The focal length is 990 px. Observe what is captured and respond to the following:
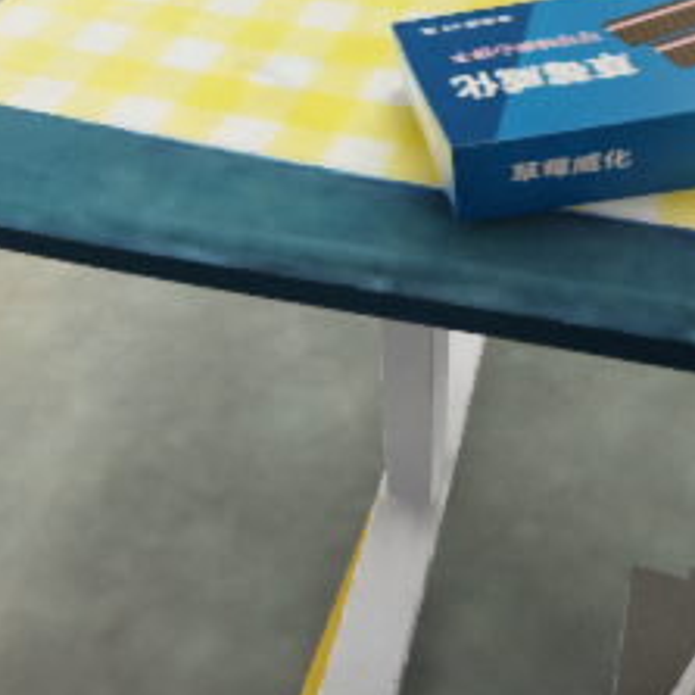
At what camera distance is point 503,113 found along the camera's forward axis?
1.221 ft

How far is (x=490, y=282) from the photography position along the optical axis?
36.9cm

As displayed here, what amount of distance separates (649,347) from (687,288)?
0.084 feet

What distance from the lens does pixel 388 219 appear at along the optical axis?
15.49 inches

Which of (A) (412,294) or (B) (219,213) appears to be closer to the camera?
(A) (412,294)

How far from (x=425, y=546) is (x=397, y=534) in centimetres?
3.2

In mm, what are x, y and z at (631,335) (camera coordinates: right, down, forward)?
(99, -6, 359)

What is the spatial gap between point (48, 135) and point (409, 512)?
2.405 ft

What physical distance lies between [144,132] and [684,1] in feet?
0.797

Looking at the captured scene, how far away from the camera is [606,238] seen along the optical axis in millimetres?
381

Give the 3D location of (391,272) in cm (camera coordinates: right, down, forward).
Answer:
(1.6, -2.9, 37.4)

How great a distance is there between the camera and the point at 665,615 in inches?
10.92

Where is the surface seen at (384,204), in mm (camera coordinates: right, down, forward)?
(15, -59, 400)

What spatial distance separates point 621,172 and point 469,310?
81 mm

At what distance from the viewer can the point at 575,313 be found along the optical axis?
1.181ft

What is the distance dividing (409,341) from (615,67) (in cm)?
52.7

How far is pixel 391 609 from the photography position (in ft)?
3.365

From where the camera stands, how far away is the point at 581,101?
373 millimetres

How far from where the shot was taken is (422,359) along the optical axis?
91.6 cm
